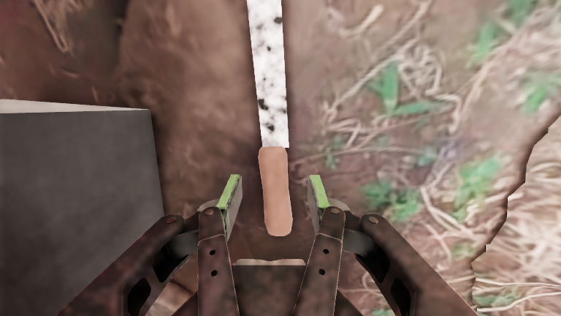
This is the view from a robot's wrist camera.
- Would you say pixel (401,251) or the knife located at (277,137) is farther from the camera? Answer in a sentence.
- Measured from the camera, the farther of pixel (401,251) and the knife located at (277,137) is the knife located at (277,137).
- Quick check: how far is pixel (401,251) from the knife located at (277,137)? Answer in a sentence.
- The direct distance between pixel (401,251) and the knife located at (277,137) works out to 11.1 centimetres.
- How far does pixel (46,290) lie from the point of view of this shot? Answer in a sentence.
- The z-distance from the camera to pixel (46,290) is 10.0 centimetres.
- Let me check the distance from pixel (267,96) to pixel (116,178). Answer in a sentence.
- The real-world distance between pixel (267,96) and pixel (116,178) is approximately 13.2 centimetres.
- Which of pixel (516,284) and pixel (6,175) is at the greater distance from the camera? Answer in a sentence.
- Between pixel (516,284) and pixel (6,175), the more distant from the lens is pixel (516,284).
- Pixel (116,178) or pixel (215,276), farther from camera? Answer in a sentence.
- Of the two, pixel (116,178) and pixel (215,276), the farther is pixel (116,178).
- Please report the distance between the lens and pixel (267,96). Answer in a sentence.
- Relative to the camera, pixel (267,96) sits at a depth of 14.5 centimetres.
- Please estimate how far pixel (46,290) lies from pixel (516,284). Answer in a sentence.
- Pixel (46,290) and pixel (516,284) are 35.9 centimetres apart.
